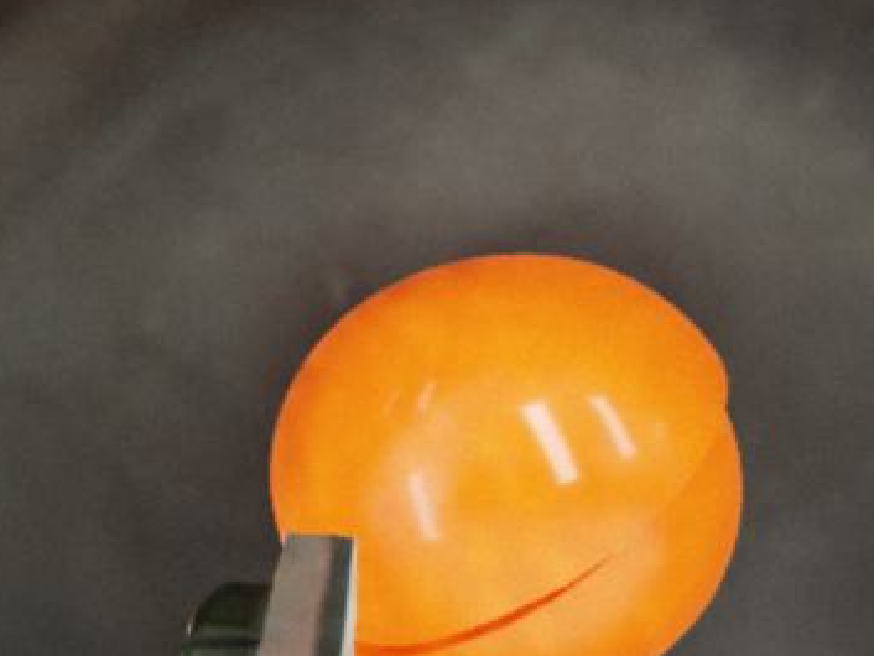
the toy tomato at (533, 429)/the spot at (382, 50) closer to jaws: the toy tomato at (533, 429)
TCP to the spot at (236, 360) along tool axis: 6.5 centimetres
offset from gripper axis to the spot at (236, 360): left: 5.7 centimetres, up: 0.4 centimetres
